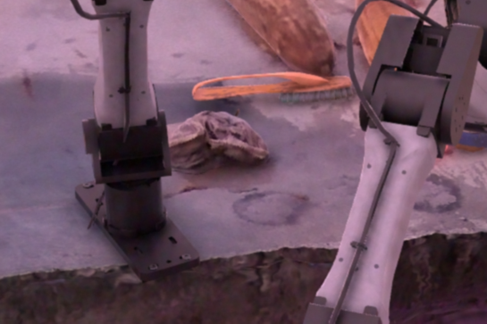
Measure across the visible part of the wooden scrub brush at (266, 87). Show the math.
True size ≈ 19.2 cm
Opposite edges: (193, 87), (350, 87)
Size in the image = 350 − 193 = 157 px
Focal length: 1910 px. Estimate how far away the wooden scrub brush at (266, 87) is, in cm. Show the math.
Depth = focal length × true size ÷ size in the image = 1910 × 19.2 ÷ 157 = 233.6 cm
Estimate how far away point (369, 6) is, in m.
2.441
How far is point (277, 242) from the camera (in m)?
2.077
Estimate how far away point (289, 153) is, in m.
2.244
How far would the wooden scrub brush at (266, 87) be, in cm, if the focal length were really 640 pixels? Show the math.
Depth = focal length × true size ÷ size in the image = 640 × 19.2 ÷ 157 = 78.3 cm
